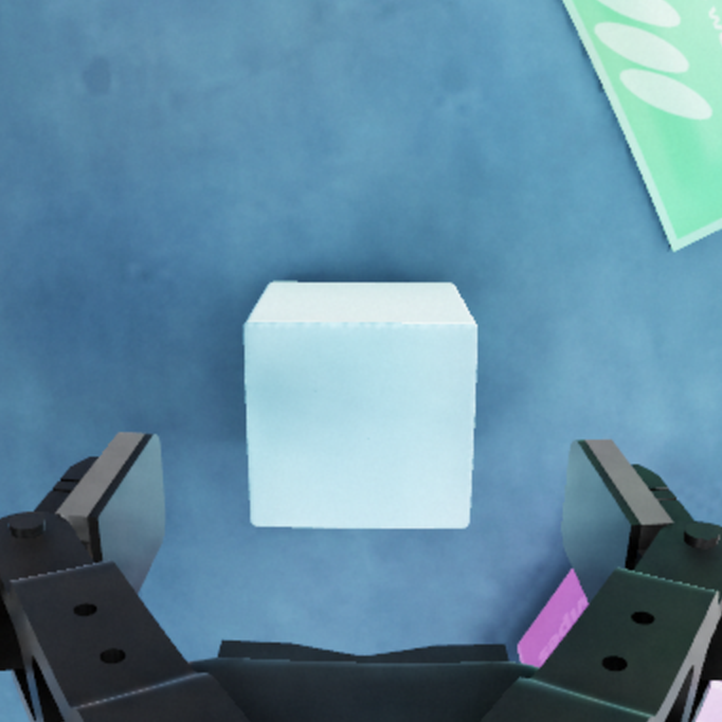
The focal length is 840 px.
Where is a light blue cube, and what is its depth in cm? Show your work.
Position in the image: (342, 444)
Edges: (246, 405), (475, 405)
Span in pixels = 475 - 246 = 229 px
Actual span: about 5.0 cm
Distance = focal length * actual span / span in pixels = 840 * 5.0 / 229 = 18.3 cm
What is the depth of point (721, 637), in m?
0.10
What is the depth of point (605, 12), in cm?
20.7
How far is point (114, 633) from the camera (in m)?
0.07
